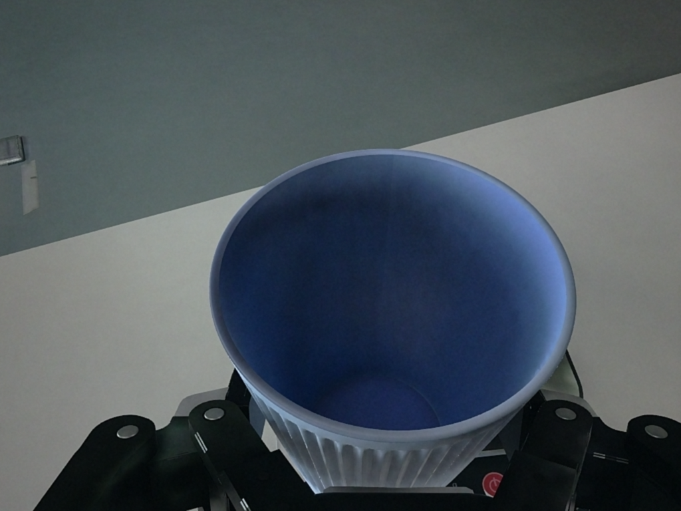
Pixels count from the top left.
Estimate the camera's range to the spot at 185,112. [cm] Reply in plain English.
Its depth is about 167 cm.
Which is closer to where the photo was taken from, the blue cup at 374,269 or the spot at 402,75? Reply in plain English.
The blue cup at 374,269 is closest.
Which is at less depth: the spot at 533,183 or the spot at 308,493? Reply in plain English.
The spot at 308,493 is the nearer one.
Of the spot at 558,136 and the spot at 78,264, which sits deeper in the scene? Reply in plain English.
The spot at 558,136, by depth.
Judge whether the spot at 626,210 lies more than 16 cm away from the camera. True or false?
true
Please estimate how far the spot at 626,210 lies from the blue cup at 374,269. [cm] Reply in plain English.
It's about 27 cm.
